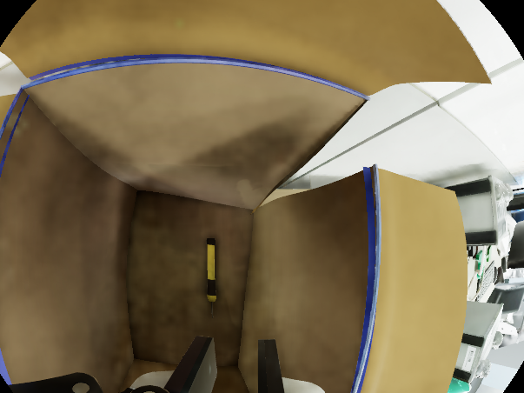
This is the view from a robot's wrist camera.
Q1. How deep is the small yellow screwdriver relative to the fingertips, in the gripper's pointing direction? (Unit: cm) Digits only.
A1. 18.2

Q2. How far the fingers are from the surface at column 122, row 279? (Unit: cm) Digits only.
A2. 21.5

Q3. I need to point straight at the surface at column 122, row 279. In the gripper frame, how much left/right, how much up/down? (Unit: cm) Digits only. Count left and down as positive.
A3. (16.0, 1.1)

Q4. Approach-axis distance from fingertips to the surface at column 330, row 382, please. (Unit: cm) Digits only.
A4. 1.2

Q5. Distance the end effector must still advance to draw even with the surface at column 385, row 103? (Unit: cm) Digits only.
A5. 3.7

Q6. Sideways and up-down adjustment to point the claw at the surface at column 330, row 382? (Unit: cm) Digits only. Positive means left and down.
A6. (-4.9, 3.0)

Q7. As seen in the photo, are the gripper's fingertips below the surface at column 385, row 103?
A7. yes

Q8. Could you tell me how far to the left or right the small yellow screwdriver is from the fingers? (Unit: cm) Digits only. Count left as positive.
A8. 5.0

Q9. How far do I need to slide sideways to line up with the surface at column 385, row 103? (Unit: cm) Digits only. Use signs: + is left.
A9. -10.5

